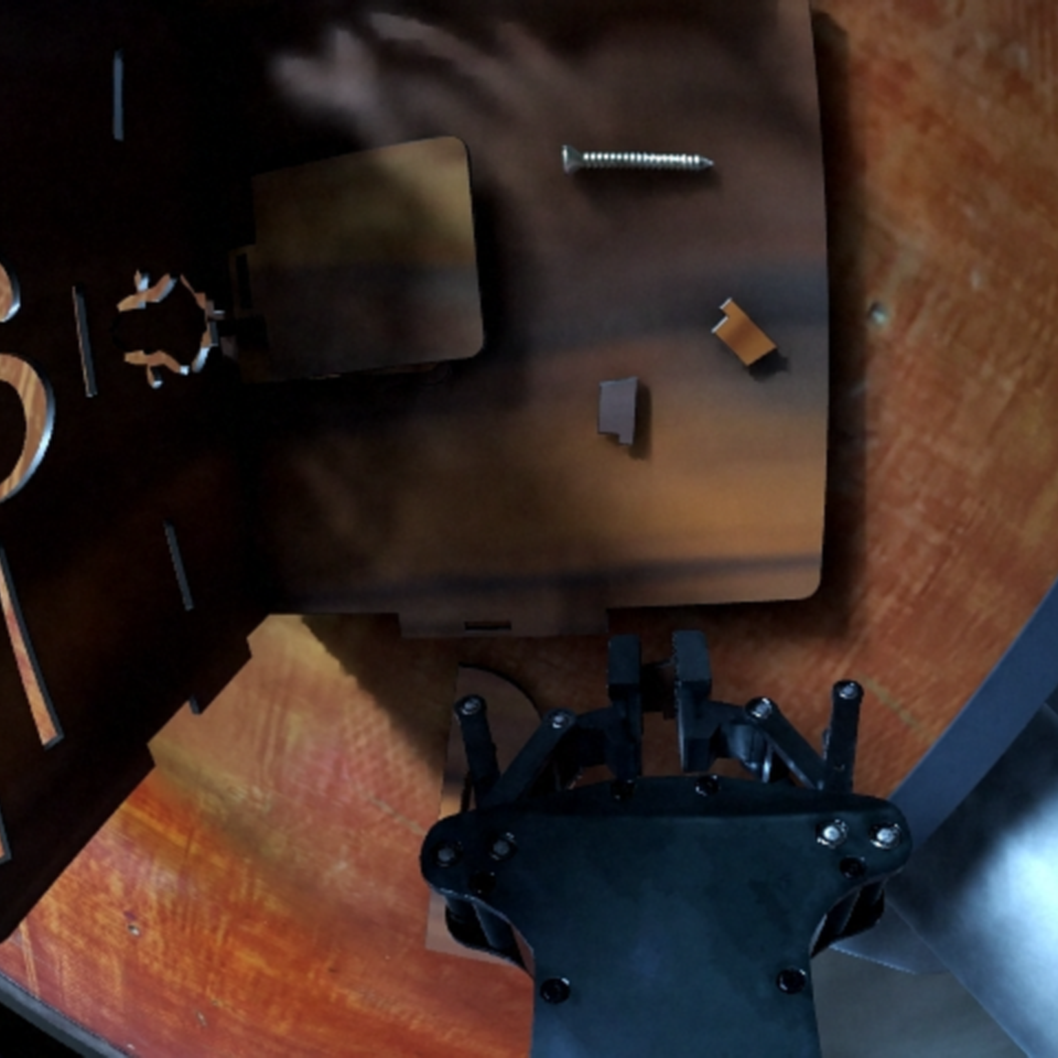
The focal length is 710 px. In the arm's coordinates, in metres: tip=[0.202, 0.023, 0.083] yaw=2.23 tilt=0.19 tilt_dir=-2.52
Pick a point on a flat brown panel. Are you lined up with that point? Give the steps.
Flat brown panel: at (331, 239)
Where the gripper would land: (650, 596)
Gap right in the picture ≈ -0.076 m
Gap up in the picture ≈ 0.111 m
Picture right, in the arm's axes = (cos(yaw), sin(yaw)) = (cos(2.23), sin(2.23)) = (-0.612, 0.790)
Picture up, in the arm's axes = (-sin(yaw), cos(yaw)) = (-0.790, -0.612)
Move = gap right × picture right + gap up × picture up = -0.076 × (-0.612, 0.790) + 0.111 × (-0.790, -0.612) = (-0.041, -0.128) m
Goal = tip + move = (0.202, 0.023) + (-0.041, -0.128) = (0.161, -0.105) m
Distance to move = √((-0.041)² + (-0.128)²) = 0.134 m
Lined up (within 0.02 m)? 0.134 ≥ 0.02, so no
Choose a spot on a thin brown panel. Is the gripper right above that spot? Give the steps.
Thin brown panel: at (252, 371)
Where the gripper would land: (650, 596)
Gap right in the picture ≈ -0.105 m
Gap up in the picture ≈ 0.079 m
Picture right, in the arm's axes = (cos(yaw), sin(yaw)) = (cos(2.23), sin(2.23)) = (-0.612, 0.790)
Picture up, in the arm's axes = (-sin(yaw), cos(yaw)) = (-0.790, -0.612)
Move = gap right × picture right + gap up × picture up = -0.105 × (-0.612, 0.790) + 0.079 × (-0.790, -0.612) = (0.002, -0.131) m
Goal = tip + move = (0.202, 0.023) + (0.002, -0.131) = (0.204, -0.108) m
Distance to move = √(0.002² + (-0.131)²) = 0.131 m
Lined up (within 0.02 m)? 0.131 ≥ 0.02, so no
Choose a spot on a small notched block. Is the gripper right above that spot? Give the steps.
Small notched block: at (750, 347)
Where the gripper would land: (650, 596)
Gap right in the picture ≈ 0.028 m
Gap up in the picture ≈ 0.075 m
Picture right, in the arm's axes = (cos(yaw), sin(yaw)) = (cos(2.23), sin(2.23)) = (-0.612, 0.790)
Picture up, in the arm's axes = (-sin(yaw), cos(yaw)) = (-0.790, -0.612)
Move = gap right × picture right + gap up × picture up = 0.028 × (-0.612, 0.790) + 0.075 × (-0.790, -0.612) = (-0.076, -0.024) m
Goal = tip + move = (0.202, 0.023) + (-0.076, -0.024) = (0.126, -0.001) m
Distance to move = √((-0.076)² + (-0.024)²) = 0.080 m
Lined up (within 0.02 m)? 0.080 ≥ 0.02, so no
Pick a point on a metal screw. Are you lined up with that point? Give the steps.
Metal screw: at (644, 162)
Where the gripper would land: (650, 596)
Gap right in the picture ≈ 0.003 m
Gap up in the picture ≈ 0.123 m
Picture right, in the arm's axes = (cos(yaw), sin(yaw)) = (cos(2.23), sin(2.23)) = (-0.612, 0.790)
Picture up, in the arm's axes = (-sin(yaw), cos(yaw)) = (-0.790, -0.612)
Move = gap right × picture right + gap up × picture up = 0.003 × (-0.612, 0.790) + 0.123 × (-0.790, -0.612) = (-0.099, -0.073) m
Goal = tip + move = (0.202, 0.023) + (-0.099, -0.073) = (0.103, -0.050) m
Distance to move = √((-0.099)² + (-0.073)²) = 0.123 m
Lined up (within 0.02 m)? 0.123 ≥ 0.02, so no
